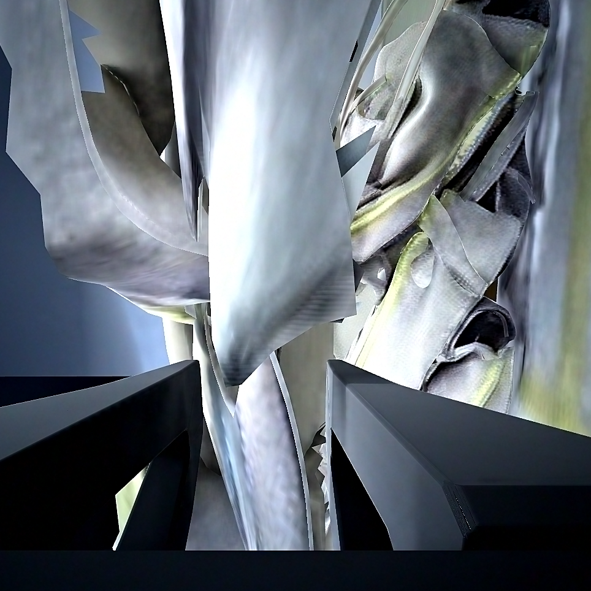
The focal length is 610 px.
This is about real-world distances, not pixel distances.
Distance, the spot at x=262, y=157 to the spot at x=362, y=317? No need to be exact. 64 cm.
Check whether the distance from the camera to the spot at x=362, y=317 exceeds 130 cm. Nope.
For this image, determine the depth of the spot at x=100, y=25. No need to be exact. 12 cm.
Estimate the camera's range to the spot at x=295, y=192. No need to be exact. 8 cm.
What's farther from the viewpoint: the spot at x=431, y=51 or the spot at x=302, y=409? The spot at x=431, y=51.
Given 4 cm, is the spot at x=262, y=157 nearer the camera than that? Nope.
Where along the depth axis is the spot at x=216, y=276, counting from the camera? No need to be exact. 8 cm.
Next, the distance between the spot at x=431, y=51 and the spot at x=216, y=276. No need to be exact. 48 cm.
